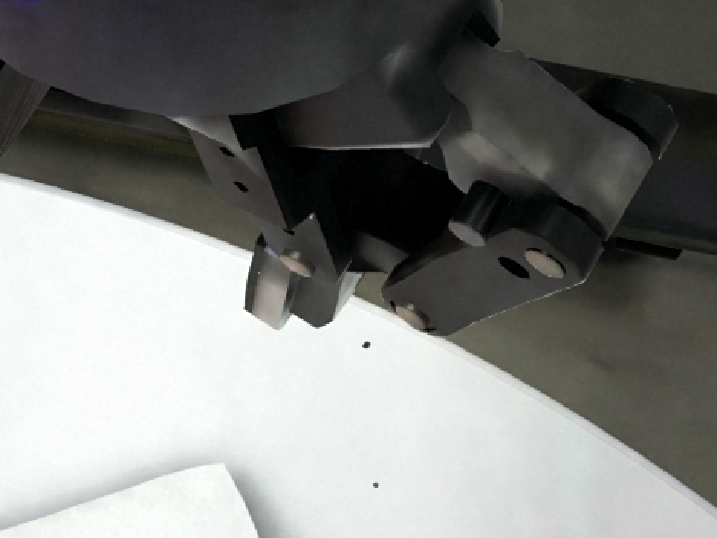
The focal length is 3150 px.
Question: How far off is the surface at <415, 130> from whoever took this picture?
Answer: Roughly 38.2 cm from the viewpoint.

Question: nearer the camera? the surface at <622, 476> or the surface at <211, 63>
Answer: Closer: the surface at <211, 63>

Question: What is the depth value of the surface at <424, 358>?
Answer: 73.9 cm, roughly.

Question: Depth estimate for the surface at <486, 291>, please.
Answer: Depth: 41.3 cm.

